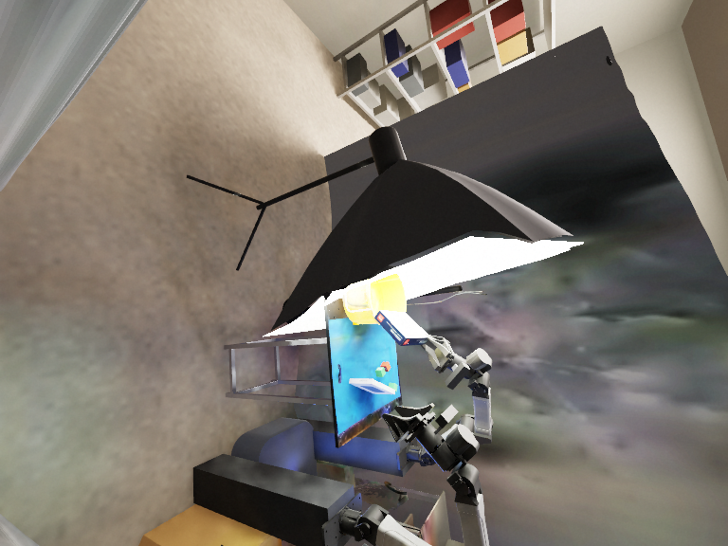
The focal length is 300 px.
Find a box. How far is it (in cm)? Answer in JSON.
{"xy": [407, 336], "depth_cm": 95.4}
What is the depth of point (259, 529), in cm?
106.7
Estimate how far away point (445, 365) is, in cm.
100.1
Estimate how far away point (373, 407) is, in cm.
121.0
